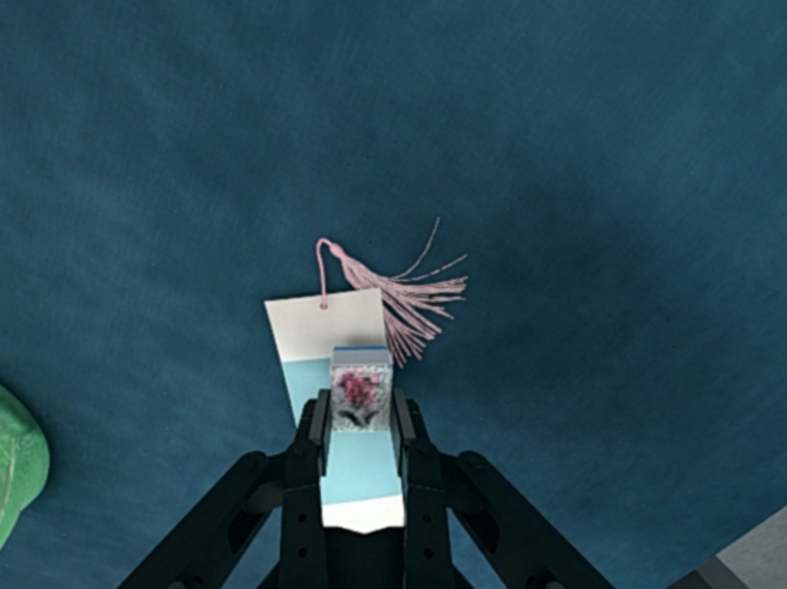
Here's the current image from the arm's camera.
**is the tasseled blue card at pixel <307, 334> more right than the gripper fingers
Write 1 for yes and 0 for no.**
0

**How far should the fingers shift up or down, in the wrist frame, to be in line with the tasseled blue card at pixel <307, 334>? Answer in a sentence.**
The tasseled blue card at pixel <307, 334> is 0.029 meters up.

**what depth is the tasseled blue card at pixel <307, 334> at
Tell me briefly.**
About 0.176 meters from the camera.

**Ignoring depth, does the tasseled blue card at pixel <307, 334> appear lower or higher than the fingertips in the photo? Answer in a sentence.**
The tasseled blue card at pixel <307, 334> is higher in the photo.

